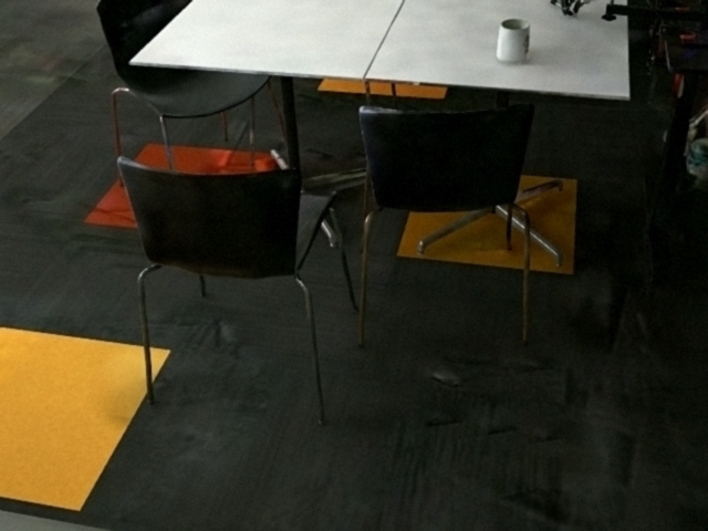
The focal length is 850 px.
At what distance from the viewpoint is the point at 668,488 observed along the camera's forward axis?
219.3 cm

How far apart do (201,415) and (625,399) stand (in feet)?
4.014

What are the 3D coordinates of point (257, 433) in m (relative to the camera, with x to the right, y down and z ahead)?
(-0.274, 0.474, 2.395)

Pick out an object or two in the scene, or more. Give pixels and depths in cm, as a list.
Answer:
- chair (495,149): 226.8 cm
- white mug (517,32): 249.1 cm

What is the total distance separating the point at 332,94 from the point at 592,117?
3.951 ft

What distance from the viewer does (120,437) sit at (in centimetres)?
240.1

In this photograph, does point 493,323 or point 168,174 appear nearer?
point 168,174

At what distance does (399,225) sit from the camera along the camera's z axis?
10.399 ft

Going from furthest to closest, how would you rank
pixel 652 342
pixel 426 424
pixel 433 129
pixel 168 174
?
1. pixel 652 342
2. pixel 426 424
3. pixel 433 129
4. pixel 168 174

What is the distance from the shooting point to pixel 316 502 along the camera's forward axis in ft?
7.220

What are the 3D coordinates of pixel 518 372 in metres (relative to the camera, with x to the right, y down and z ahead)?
(0.493, 0.320, 2.543)

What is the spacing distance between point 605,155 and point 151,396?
2103 mm

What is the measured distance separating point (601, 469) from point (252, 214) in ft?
3.731

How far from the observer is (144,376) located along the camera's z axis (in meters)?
2.589

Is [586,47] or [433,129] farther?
[586,47]

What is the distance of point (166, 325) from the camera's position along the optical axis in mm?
2772

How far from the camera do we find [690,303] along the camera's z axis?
2757 mm

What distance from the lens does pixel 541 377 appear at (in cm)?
252.2
